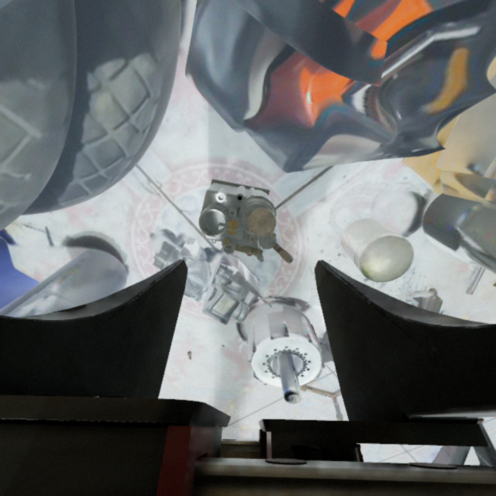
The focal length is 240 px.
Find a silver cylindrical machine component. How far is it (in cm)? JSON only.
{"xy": [291, 339], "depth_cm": 30.0}
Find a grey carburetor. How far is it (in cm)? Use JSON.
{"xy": [247, 212], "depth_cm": 21.9}
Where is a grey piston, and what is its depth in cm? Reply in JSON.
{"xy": [376, 263], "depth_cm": 26.4}
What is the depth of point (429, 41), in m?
0.20
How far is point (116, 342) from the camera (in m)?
0.08
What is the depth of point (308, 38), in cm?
12.7
